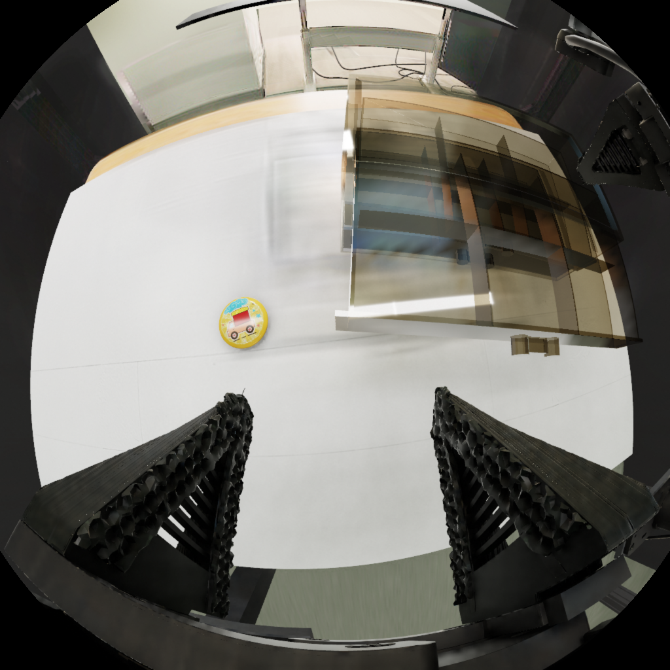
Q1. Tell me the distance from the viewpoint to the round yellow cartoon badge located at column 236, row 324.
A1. 8.2 in

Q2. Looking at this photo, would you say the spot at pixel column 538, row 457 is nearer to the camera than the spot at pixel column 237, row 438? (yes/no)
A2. yes

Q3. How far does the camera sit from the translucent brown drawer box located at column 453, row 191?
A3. 6.3 in

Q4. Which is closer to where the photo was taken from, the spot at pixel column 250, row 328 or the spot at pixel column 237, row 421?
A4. the spot at pixel column 237, row 421

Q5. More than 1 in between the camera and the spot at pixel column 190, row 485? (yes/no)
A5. yes

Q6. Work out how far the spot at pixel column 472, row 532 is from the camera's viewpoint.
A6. 2.4 in

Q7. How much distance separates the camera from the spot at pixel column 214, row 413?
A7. 2.9 in

